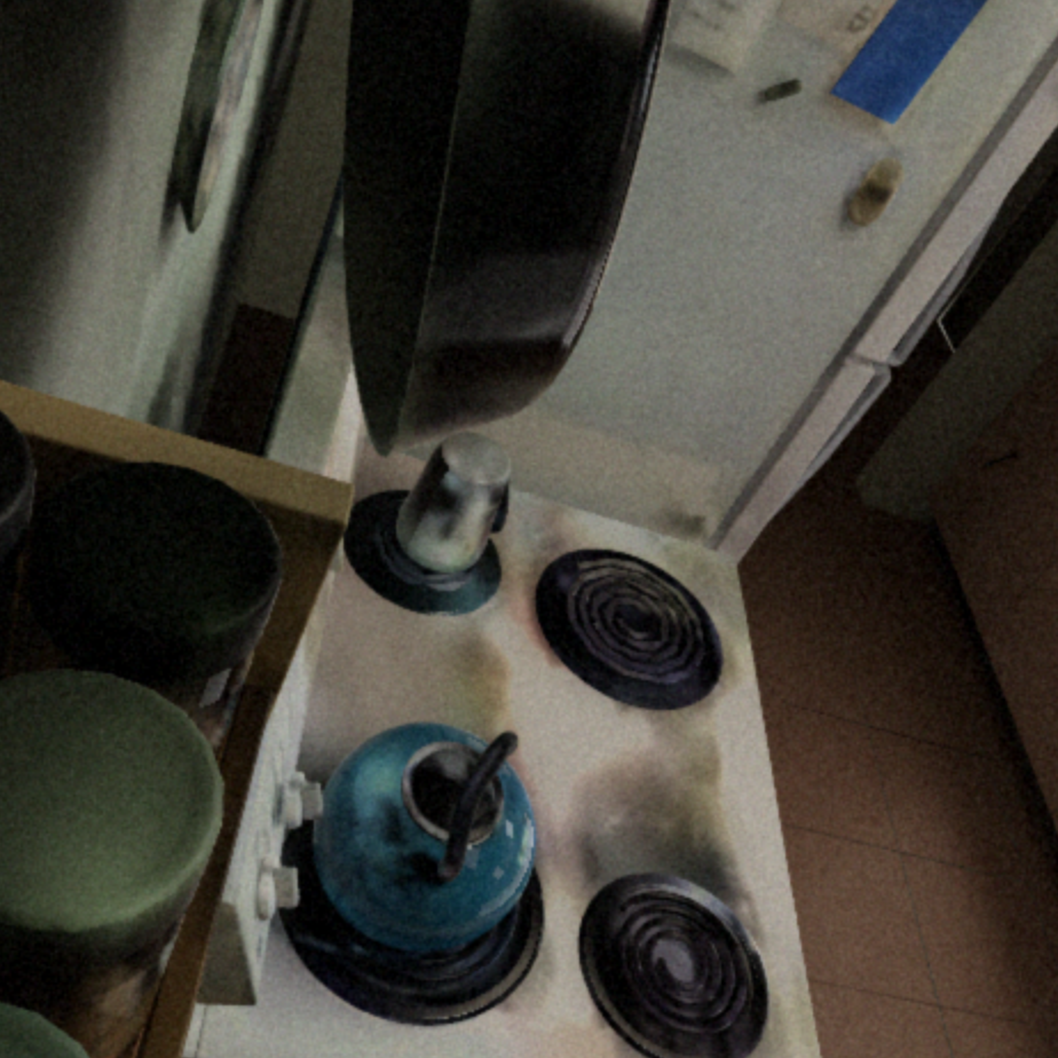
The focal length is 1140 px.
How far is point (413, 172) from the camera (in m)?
0.46
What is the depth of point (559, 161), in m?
0.25
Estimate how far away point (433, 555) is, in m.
1.24
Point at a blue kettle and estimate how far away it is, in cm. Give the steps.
Position in the image: (431, 834)
Opposite edges: (424, 721), (424, 949)
Apparent span = 949 - 721 = 228 px
True span: about 19.0 cm
Distance from the camera = focal length * true span / apparent span = 1140 * 19.0 / 228 = 95.0 cm
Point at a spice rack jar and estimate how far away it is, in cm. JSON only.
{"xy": [26, 839], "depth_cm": 14.5}
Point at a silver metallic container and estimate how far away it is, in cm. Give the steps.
Position in the image: (475, 463)
Opposite edges: (423, 566), (495, 442)
Apparent span = sqrt((495 - 423)^2 + (566 - 442)^2) = 143 px
True span: about 15.8 cm
Distance from the camera = focal length * true span / apparent span = 1140 * 15.8 / 143 = 126.0 cm
